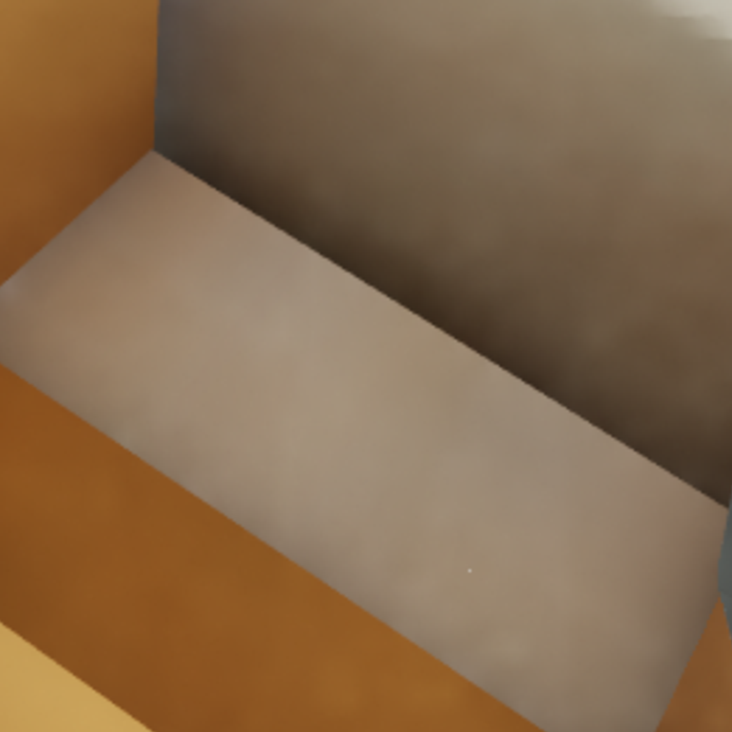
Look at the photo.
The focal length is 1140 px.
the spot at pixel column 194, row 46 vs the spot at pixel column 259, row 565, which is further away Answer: spot at pixel column 194, row 46
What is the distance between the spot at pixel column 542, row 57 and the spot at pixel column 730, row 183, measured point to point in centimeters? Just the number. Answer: 18.0
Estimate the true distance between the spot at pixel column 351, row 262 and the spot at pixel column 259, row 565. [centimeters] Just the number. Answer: 39.4
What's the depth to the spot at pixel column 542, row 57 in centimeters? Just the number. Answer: 93.7
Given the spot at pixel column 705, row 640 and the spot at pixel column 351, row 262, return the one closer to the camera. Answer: spot at pixel column 705, row 640
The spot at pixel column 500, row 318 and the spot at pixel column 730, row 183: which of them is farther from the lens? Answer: spot at pixel column 500, row 318
